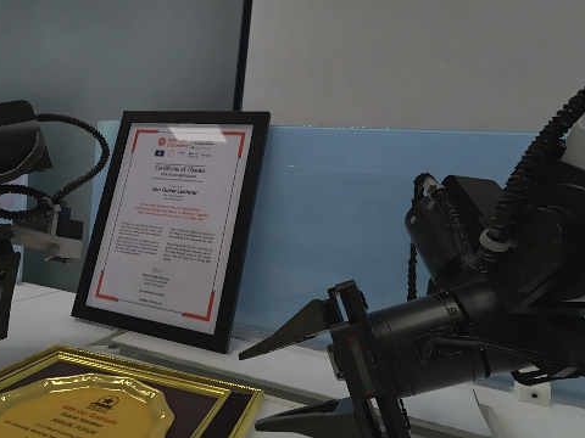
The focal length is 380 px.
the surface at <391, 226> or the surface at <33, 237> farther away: surface at <391, 226>
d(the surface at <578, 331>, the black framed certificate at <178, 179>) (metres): 0.473
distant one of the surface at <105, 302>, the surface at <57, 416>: surface at <105, 302>
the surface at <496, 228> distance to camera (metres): 0.197
